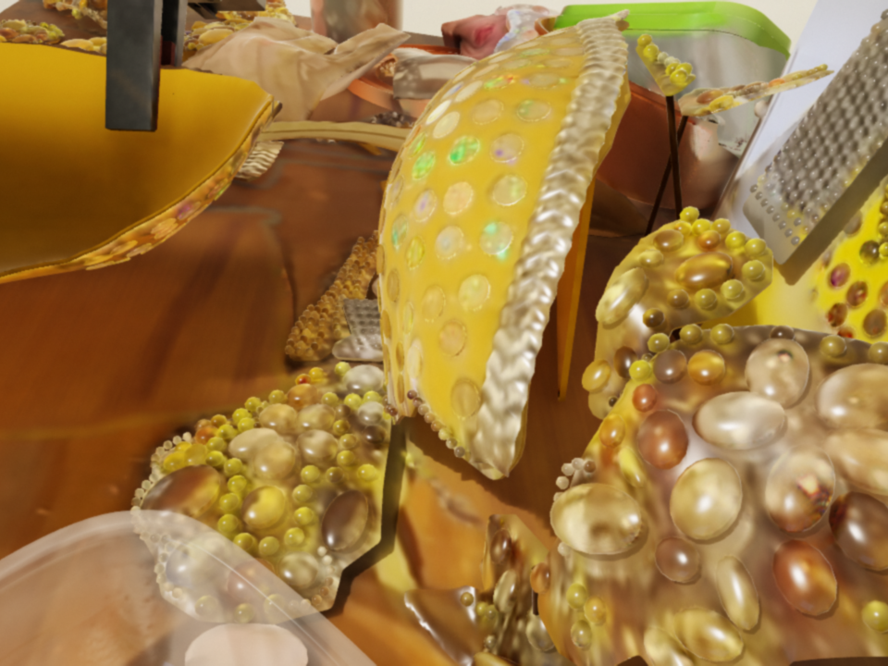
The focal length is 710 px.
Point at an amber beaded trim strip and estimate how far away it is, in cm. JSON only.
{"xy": [319, 340], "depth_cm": 30.8}
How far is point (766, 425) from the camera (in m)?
0.146
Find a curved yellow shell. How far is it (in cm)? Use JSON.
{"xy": [481, 228], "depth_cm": 20.4}
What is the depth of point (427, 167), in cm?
22.6
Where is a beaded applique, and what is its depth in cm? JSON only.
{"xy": [820, 458], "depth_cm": 14.1}
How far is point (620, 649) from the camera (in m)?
0.153
